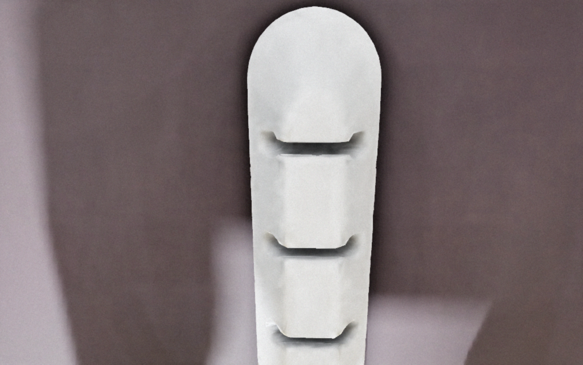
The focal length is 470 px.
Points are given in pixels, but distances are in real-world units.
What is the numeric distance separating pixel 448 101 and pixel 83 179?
0.197 feet

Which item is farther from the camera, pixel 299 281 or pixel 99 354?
pixel 99 354

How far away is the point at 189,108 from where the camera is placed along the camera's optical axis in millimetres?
74

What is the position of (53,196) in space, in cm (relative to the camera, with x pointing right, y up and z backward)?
(-4.0, -0.2, -8.0)

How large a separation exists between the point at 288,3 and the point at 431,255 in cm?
4.7

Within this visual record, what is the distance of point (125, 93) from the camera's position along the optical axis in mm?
73

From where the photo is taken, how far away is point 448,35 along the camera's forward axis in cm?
6.9

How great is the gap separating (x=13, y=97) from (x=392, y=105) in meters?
0.059

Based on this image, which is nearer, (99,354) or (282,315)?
(282,315)

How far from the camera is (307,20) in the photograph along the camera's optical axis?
0.061 meters

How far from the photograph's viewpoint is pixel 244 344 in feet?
0.294

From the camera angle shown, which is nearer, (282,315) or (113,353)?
(282,315)

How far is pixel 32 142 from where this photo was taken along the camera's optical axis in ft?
0.252

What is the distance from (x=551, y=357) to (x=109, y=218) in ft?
0.276

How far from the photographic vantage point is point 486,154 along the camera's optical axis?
7.5 cm

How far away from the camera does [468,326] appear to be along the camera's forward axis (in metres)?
0.086

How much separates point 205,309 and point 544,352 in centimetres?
6.3

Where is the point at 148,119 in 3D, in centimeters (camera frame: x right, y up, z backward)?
(-2.3, 1.0, -7.5)

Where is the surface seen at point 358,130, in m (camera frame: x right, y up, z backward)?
(0.009, 0.007, -0.062)

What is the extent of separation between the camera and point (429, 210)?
7.8cm

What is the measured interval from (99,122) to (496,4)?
0.204 ft
